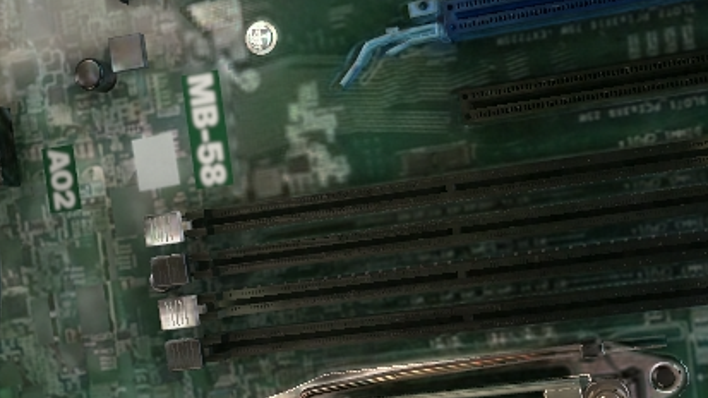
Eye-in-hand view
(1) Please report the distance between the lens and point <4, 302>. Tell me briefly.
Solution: Around 301 millimetres.
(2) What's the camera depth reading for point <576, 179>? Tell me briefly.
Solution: That's 265 millimetres.
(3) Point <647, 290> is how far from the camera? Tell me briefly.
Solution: I'd say 262 millimetres.
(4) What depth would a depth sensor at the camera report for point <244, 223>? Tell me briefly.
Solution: About 282 millimetres.
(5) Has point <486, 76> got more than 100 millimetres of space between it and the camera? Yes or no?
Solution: Yes
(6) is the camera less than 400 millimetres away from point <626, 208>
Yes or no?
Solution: Yes
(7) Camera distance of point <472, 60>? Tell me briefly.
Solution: About 274 millimetres from the camera.
